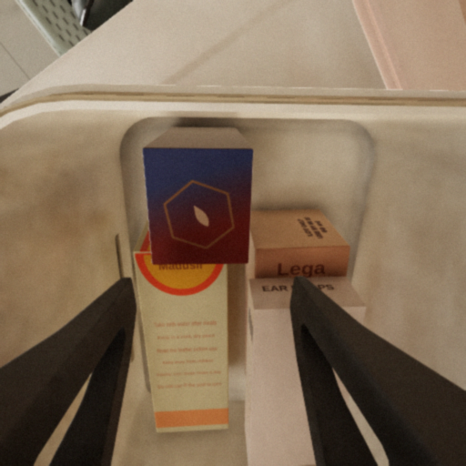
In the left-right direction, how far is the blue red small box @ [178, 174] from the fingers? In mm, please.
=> left: 11
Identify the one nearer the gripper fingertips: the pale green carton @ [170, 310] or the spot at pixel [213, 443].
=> pale green carton @ [170, 310]
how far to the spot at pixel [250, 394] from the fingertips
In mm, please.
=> 86
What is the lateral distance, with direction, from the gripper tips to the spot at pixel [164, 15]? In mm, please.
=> left: 23
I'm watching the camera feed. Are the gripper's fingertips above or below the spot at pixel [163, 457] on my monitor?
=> above
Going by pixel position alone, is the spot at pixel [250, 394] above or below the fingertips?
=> below
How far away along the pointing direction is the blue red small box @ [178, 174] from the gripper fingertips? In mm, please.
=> 27
